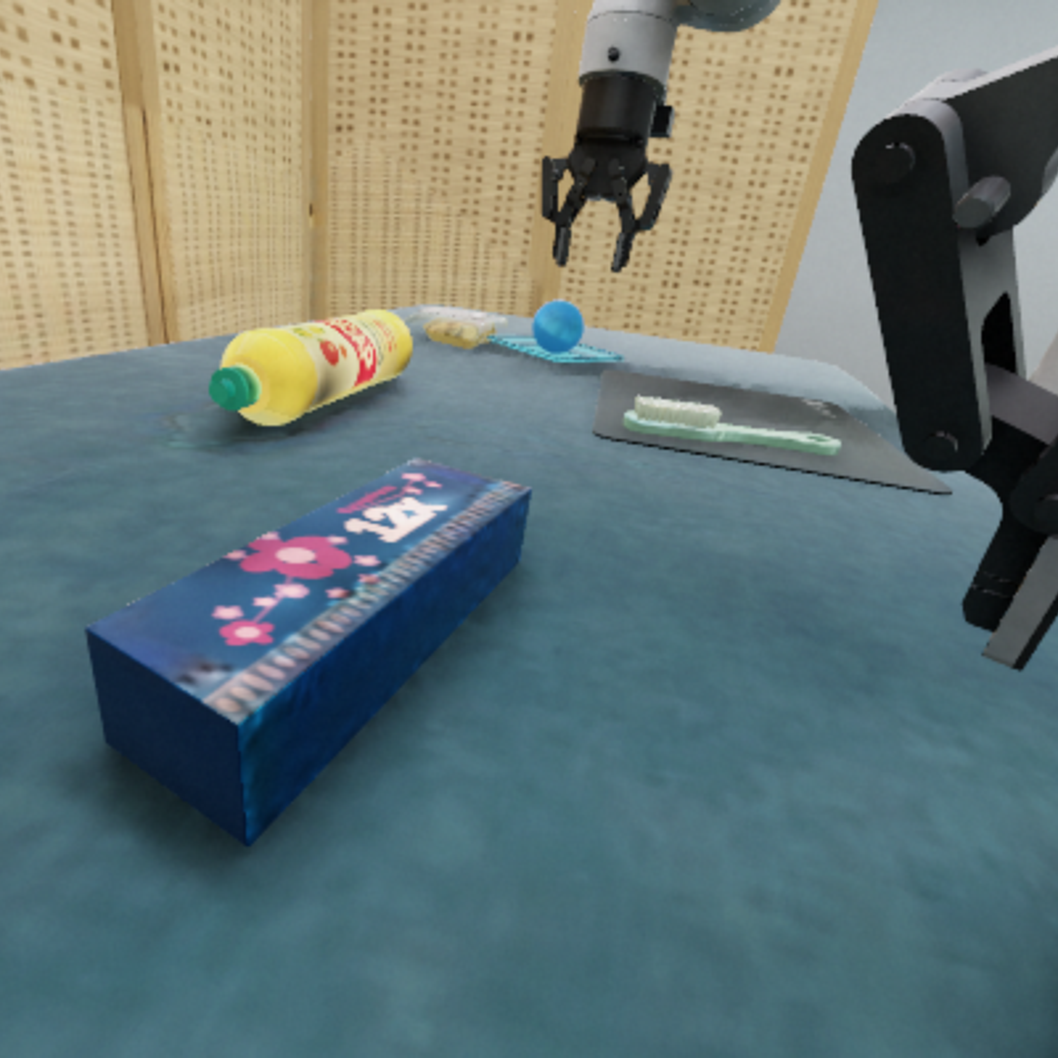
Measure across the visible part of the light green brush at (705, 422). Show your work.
Actual size ~ 16.2 cm
Edges: (626, 412), (838, 440)
Apparent size = sqrt((838 - 626)**2 + (440 - 412)**2) = 214 px
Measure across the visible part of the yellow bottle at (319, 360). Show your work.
Actual size ~ 5.3 cm
Edges: (307, 323), (333, 401)
Apparent size = sqrt((333 - 307)**2 + (401 - 323)**2) = 82 px
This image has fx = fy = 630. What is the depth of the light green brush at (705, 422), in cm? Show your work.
Distance = focal length * actual size / apparent size = 630 * 16.2 / 214 = 47.7 cm
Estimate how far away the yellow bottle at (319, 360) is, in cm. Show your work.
Distance = focal length * actual size / apparent size = 630 * 5.3 / 82 = 40.7 cm
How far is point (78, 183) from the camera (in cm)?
72.0
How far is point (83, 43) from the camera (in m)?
0.690
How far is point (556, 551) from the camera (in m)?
0.287
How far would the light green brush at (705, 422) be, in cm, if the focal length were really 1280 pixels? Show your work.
Distance = focal length * actual size / apparent size = 1280 * 16.2 / 214 = 96.9 cm
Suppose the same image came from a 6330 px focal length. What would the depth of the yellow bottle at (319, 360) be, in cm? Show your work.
Distance = focal length * actual size / apparent size = 6330 * 5.3 / 82 = 409.1 cm
